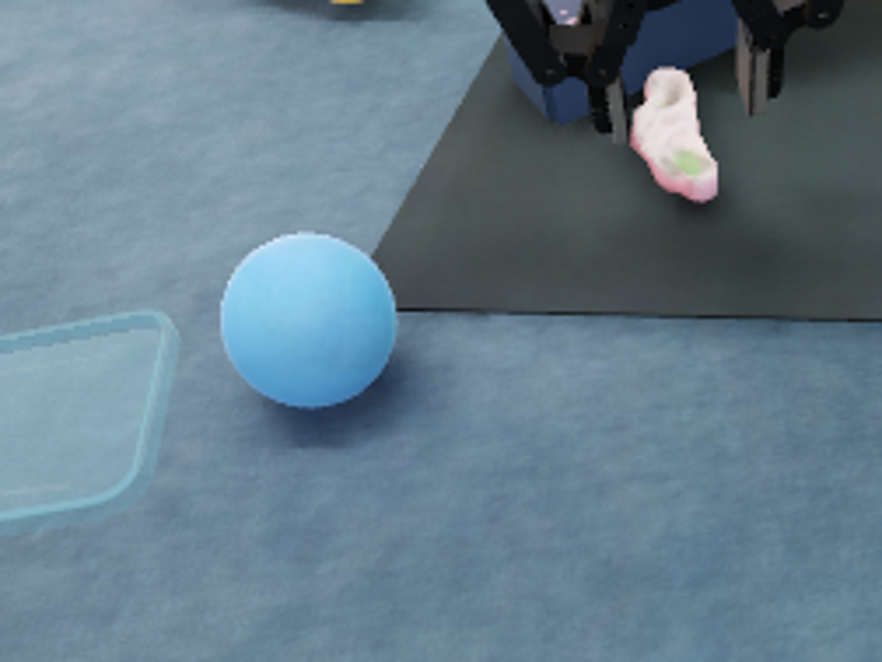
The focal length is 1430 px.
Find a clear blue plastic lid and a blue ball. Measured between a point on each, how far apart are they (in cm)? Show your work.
Clear blue plastic lid: at (36, 471), depth ≈ 52.1 cm
Blue ball: at (327, 292), depth ≈ 49.2 cm
Gap across the image ≈ 12.8 cm
Depth gap = 52.1 - 49.2 = 2.9 cm
Straight-line distance = sqrt(gap across the image^2 + depth gap^2) = sqrt(12.8^2 + 2.9^2) = 13.1 cm
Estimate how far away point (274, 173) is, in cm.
66.4
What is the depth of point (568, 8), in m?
0.646
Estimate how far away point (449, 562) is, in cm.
46.2
